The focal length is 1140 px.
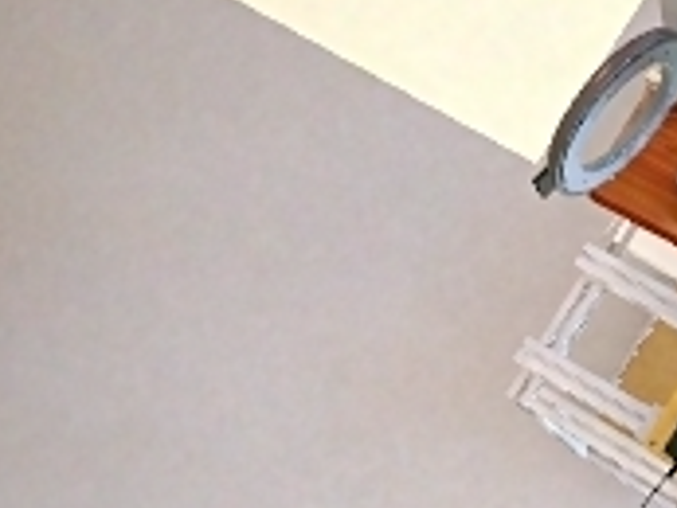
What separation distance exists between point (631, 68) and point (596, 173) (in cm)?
18.5

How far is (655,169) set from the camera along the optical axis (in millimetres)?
1582

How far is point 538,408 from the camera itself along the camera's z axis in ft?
5.117

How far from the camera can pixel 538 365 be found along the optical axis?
1.519 metres

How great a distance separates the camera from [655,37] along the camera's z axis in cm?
129.9

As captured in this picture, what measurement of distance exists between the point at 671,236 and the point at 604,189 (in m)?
0.119

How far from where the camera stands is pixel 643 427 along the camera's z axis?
1.434m

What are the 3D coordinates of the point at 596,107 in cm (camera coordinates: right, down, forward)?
(29.8, -17.2, 130.0)

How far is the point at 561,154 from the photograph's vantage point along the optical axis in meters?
1.327

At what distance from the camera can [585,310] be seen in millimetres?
1577

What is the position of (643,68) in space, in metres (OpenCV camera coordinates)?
(0.359, -0.222, 1.317)

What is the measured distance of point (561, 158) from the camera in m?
1.338

